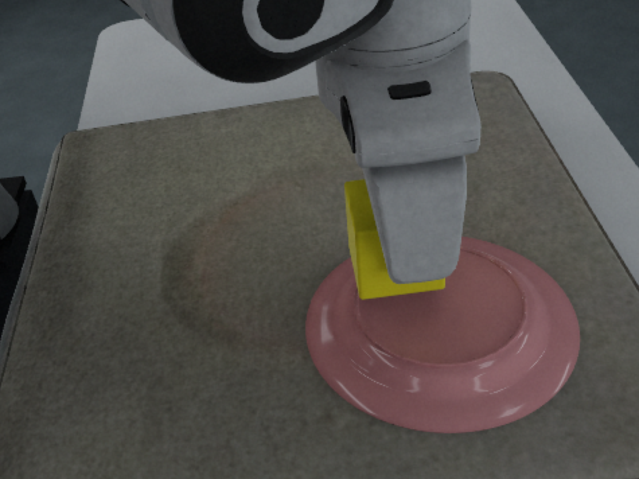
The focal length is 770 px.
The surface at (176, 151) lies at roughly 0.795 meters from the camera.
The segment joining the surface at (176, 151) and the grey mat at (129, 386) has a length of 0.310 meters.
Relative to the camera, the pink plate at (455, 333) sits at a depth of 0.548 meters.
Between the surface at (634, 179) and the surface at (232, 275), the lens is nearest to the surface at (232, 275).
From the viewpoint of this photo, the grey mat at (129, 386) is 0.560 meters away.
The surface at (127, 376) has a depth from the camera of 0.568 meters.
